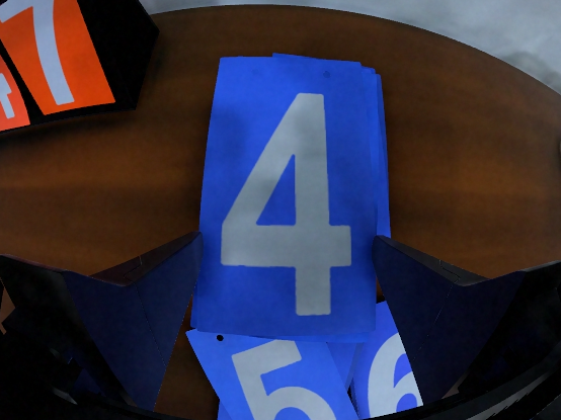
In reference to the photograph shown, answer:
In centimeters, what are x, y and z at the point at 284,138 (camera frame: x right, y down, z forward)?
(0.2, -3.4, 11.8)

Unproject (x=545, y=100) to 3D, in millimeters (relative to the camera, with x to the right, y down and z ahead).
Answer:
(389, -152, 207)

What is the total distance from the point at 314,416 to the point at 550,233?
30.2 centimetres

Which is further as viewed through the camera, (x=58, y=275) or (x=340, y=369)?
(x=340, y=369)

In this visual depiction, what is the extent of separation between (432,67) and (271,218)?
218 mm

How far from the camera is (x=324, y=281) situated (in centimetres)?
10.7

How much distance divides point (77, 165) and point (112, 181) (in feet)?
0.137

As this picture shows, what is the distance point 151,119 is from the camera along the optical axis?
0.538 feet

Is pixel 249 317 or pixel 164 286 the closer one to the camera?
pixel 164 286

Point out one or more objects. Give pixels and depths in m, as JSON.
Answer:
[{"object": "blue card", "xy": [271, 171], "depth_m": 0.115}]

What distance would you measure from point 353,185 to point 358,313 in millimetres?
58

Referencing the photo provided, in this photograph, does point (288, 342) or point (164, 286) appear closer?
point (164, 286)

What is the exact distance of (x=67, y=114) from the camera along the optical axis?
153 millimetres

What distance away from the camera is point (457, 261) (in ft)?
0.533

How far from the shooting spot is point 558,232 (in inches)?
6.92

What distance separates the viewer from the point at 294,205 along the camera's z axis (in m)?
0.113

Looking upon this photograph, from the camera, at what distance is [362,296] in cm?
10.7

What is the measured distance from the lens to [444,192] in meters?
0.170
